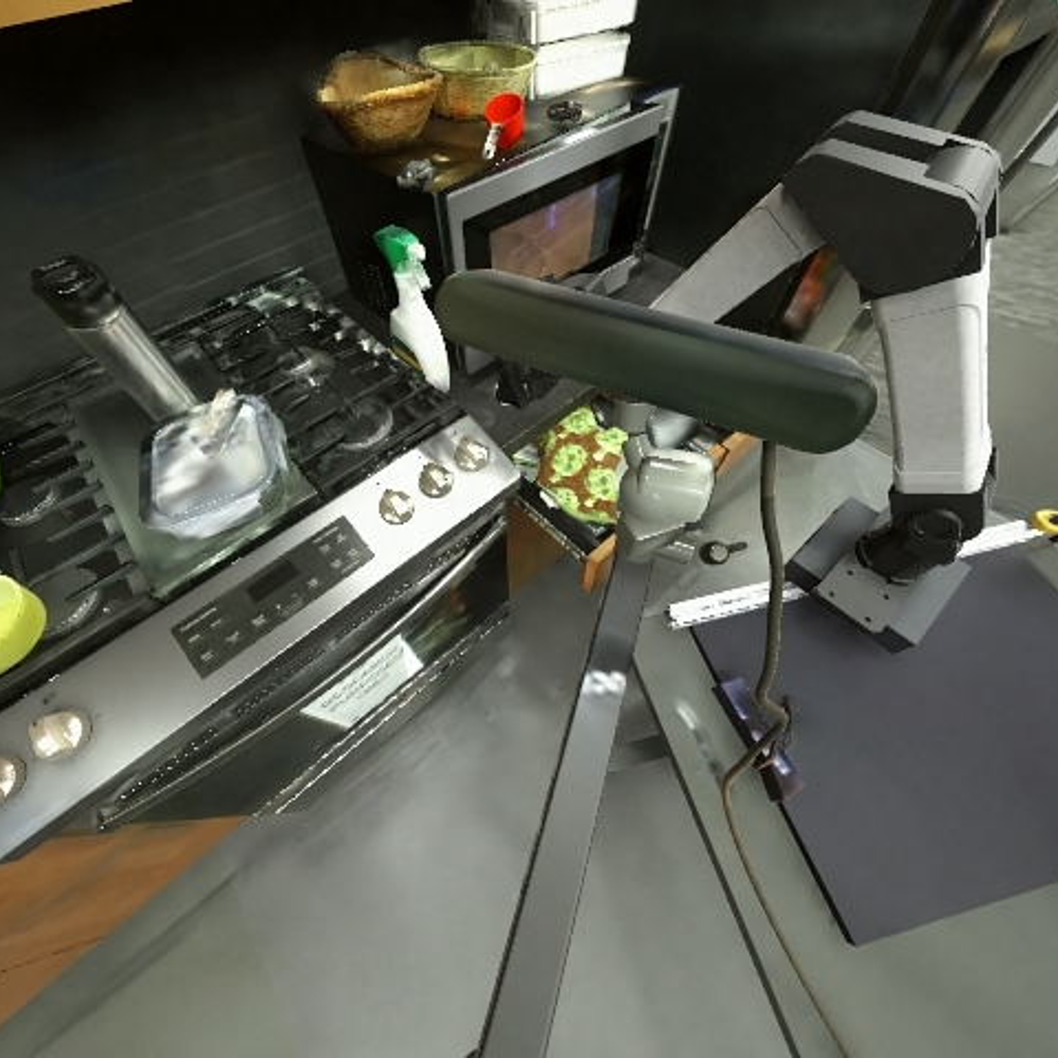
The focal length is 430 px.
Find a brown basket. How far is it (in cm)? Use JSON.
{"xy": [386, 93], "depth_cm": 61.4}
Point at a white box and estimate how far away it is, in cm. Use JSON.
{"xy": [591, 56], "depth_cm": 75.6}
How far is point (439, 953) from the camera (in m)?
1.044
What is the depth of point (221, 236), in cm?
83.2
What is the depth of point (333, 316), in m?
0.825
